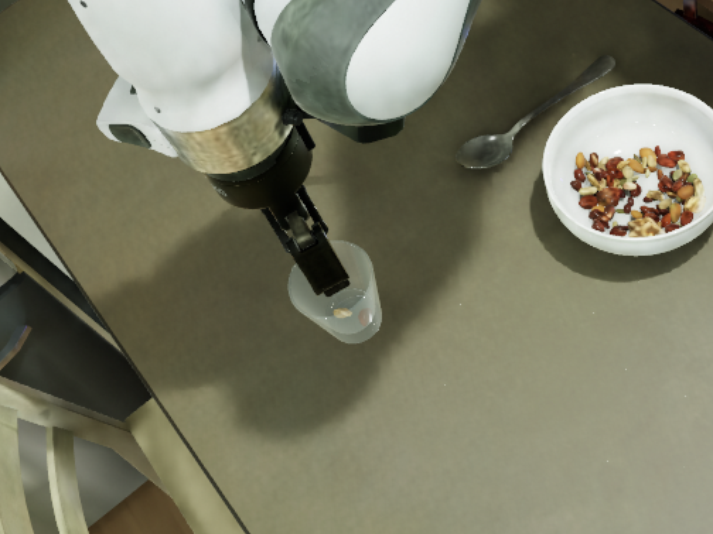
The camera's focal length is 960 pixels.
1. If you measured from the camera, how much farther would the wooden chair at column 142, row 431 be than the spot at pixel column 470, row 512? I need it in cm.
47.9 cm
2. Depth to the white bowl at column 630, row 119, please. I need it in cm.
88.0 cm
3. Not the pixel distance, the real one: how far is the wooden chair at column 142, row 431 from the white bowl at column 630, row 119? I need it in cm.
74.0 cm
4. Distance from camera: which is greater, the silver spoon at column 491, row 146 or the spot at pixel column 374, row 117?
the silver spoon at column 491, row 146
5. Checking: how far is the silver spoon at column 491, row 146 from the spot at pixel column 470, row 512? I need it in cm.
36.1 cm
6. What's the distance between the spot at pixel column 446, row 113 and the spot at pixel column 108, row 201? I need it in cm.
37.3 cm
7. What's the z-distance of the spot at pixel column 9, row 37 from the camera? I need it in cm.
122.0 cm
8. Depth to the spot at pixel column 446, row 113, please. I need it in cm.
98.3 cm
